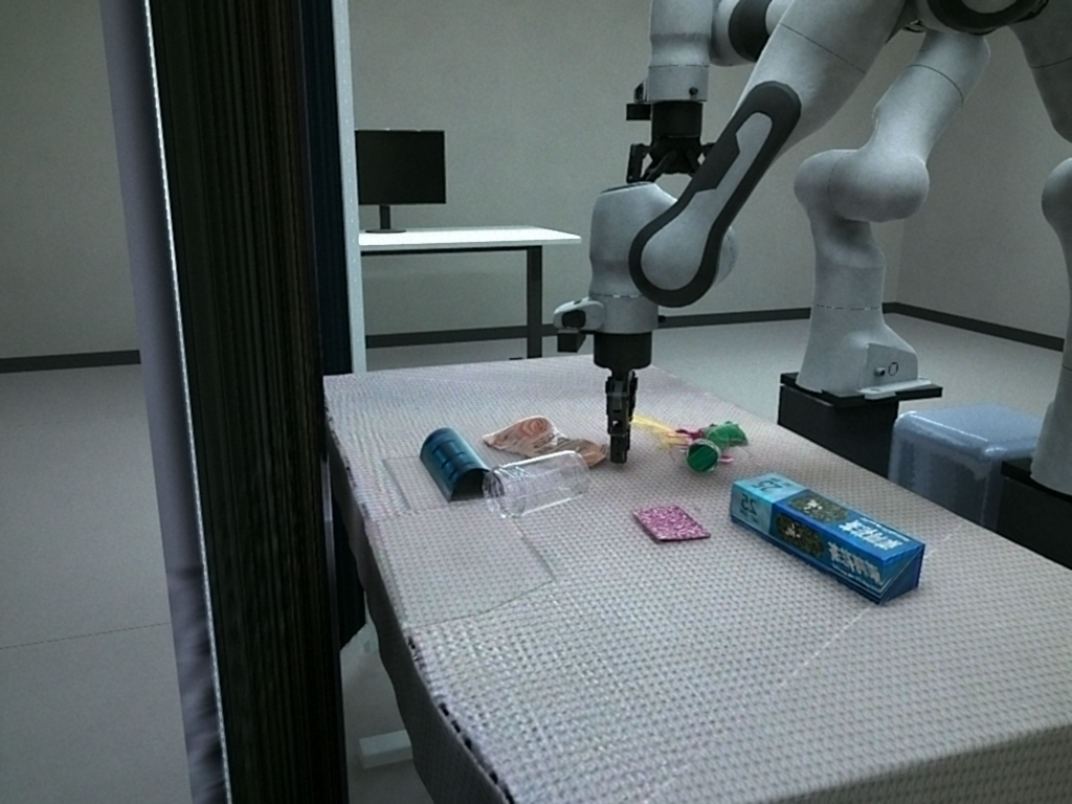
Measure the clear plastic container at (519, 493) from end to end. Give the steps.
Physical span: about 12.4 cm
Endpoints: (484, 497), (590, 474)
Span in the image = sqrt((590 - 484)^2 + (497 - 474)^2) = 108 px
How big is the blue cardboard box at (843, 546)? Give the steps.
Physical span: about 21.5 cm
Endpoints: (730, 494), (919, 582)
Span in the image = sqrt((919 - 730)^2 + (582 - 494)^2) = 208 px
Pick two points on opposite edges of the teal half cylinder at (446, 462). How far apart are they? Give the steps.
Physical span: about 6.3 cm
Endpoints: (430, 476), (469, 444)
Span in the image = sqrt((469 - 430)^2 + (476 - 444)^2) = 50 px
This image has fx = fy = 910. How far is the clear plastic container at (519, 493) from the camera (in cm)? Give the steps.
Depth = focal length * physical span / span in the image = 910 * 12.4 / 108 = 104.5 cm
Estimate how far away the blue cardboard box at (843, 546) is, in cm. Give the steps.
Depth = focal length * physical span / span in the image = 910 * 21.5 / 208 = 94.1 cm
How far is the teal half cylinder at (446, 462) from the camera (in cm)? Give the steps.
Depth = focal length * physical span / span in the image = 910 * 6.3 / 50 = 114.7 cm
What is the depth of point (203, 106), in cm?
58.5
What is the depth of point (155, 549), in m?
2.641
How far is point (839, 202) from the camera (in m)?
1.433
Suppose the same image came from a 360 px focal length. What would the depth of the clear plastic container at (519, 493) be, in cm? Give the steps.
Depth = focal length * physical span / span in the image = 360 * 12.4 / 108 = 41.3 cm
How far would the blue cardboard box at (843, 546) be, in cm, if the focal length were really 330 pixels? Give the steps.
Depth = focal length * physical span / span in the image = 330 * 21.5 / 208 = 34.1 cm
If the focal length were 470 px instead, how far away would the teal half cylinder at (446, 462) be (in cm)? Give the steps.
Depth = focal length * physical span / span in the image = 470 * 6.3 / 50 = 59.2 cm
